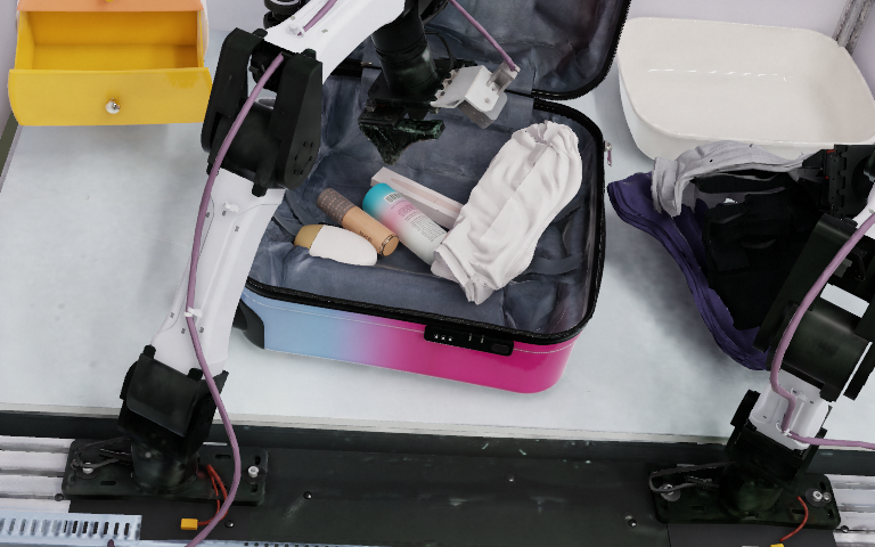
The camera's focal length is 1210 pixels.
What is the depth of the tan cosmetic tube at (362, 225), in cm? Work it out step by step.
Real span ≈ 7.6 cm
Endpoints: (345, 213), (394, 249)
Span in the image = √((394 - 345)² + (249 - 213)²) = 61 px
Distance = focal length × real span / span in the image = 1210 × 7.6 / 61 = 150.8 cm
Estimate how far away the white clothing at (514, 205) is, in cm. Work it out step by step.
Real span ≈ 23.0 cm
Endpoints: (461, 286), (567, 126)
Span in the image = √((567 - 461)² + (286 - 126)²) = 192 px
Distance = focal length × real span / span in the image = 1210 × 23.0 / 192 = 144.9 cm
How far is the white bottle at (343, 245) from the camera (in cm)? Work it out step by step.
Real span ≈ 7.7 cm
Endpoints: (314, 239), (376, 252)
Span in the image = √((376 - 314)² + (252 - 239)²) = 63 px
Distance = focal length × real span / span in the image = 1210 × 7.7 / 63 = 147.9 cm
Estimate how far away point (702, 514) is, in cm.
127.3
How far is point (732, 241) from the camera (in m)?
1.38
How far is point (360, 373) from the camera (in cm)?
137.1
